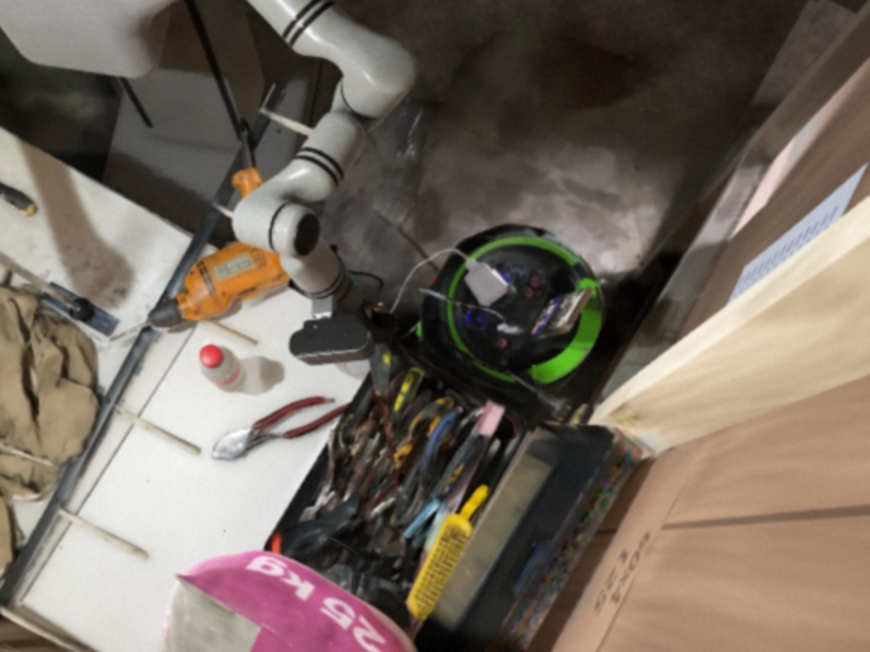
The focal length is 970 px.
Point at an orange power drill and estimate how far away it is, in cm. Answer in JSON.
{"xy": [229, 283], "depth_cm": 142.7}
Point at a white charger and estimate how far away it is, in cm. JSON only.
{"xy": [486, 286], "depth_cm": 144.6}
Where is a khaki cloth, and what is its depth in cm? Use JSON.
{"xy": [15, 418], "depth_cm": 139.8}
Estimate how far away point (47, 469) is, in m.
1.42
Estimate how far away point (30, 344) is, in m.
1.46
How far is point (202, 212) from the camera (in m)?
2.02
